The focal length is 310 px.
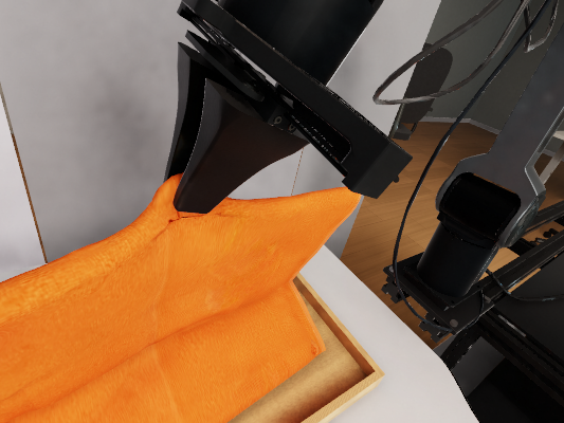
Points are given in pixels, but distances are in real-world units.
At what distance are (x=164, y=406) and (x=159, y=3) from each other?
0.389 m

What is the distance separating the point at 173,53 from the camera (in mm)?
370

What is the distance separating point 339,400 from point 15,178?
1.344ft

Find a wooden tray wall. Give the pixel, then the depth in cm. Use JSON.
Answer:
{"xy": [374, 380], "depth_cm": 33.1}

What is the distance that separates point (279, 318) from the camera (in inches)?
13.87

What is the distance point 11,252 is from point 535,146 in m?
0.603

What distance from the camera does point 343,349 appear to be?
0.376m

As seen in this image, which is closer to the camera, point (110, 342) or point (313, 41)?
point (313, 41)

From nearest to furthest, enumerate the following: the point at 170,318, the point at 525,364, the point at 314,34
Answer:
the point at 314,34 → the point at 170,318 → the point at 525,364

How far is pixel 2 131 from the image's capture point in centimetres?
32.3

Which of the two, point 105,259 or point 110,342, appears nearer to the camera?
point 105,259

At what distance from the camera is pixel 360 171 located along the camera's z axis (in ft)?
0.316

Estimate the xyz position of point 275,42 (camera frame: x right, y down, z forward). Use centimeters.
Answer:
(-0.2, -6.2, 11.6)

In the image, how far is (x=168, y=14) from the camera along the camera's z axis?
347 millimetres

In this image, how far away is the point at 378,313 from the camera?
445 millimetres

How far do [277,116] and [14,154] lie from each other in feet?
1.134

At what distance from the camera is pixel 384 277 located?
1679mm

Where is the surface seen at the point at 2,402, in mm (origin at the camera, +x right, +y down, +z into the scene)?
(-159, 109, 188)
